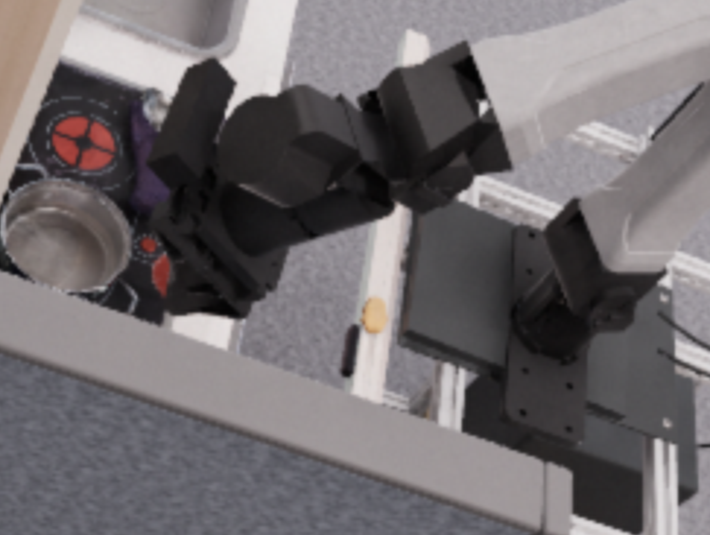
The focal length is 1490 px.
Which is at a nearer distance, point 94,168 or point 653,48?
point 653,48

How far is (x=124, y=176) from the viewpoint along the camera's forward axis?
116.4 cm

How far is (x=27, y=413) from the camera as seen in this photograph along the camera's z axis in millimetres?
786

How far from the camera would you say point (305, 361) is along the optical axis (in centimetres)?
195.3

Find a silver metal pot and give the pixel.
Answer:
(74, 258)

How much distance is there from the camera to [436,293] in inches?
47.85

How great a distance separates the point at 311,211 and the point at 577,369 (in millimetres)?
369

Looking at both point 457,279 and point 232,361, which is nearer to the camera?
point 232,361

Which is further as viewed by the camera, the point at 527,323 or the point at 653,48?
the point at 527,323

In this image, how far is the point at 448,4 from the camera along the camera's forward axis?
2469 mm

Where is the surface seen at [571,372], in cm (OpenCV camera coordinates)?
(17.4, 8.4, 121.5)

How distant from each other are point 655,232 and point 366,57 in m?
1.30

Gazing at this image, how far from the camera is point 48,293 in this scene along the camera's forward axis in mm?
761

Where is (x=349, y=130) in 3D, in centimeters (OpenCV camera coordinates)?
(-0.4, -8.3, 89.3)

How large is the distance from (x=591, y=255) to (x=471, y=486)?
0.35 meters

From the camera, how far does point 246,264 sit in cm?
98.2

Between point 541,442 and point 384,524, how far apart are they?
0.78 m

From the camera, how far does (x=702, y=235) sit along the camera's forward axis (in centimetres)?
241.3
